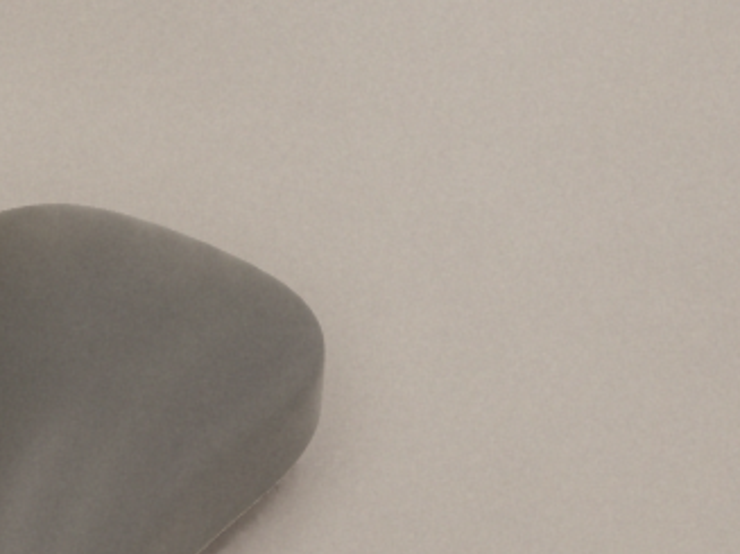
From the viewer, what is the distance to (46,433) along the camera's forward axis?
25.1 cm

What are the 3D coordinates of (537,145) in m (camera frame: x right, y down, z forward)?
(0.028, -0.022, 0.366)

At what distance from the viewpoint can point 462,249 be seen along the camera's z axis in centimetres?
34.0

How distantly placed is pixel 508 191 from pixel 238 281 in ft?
0.272

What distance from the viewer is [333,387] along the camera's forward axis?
0.310 m

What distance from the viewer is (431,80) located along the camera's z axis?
1.251 ft

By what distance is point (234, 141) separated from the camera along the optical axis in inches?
14.22

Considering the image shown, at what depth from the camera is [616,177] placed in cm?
35.9

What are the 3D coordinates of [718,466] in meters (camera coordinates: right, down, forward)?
(0.048, 0.026, 0.301)

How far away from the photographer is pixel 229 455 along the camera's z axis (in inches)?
10.51

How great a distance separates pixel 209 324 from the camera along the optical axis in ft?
0.891

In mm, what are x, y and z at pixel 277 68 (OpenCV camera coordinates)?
(-16, -37, 381)

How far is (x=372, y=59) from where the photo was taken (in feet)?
1.266

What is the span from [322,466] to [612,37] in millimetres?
134
